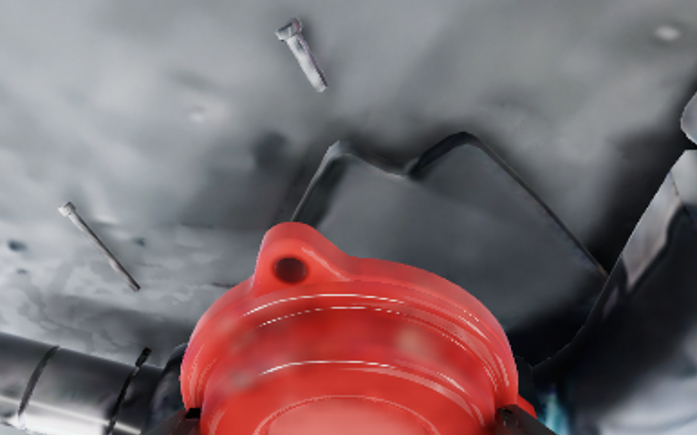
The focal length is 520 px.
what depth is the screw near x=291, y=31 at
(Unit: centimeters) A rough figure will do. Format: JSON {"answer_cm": 13}
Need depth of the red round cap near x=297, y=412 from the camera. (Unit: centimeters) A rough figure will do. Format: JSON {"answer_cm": 8}
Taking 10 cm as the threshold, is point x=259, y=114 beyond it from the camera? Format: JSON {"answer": true}
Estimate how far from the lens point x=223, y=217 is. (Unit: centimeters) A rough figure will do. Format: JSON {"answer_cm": 16}
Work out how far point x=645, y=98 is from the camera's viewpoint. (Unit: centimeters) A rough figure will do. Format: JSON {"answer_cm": 14}
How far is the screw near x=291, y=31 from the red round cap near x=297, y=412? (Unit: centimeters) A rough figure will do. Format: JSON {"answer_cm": 9}
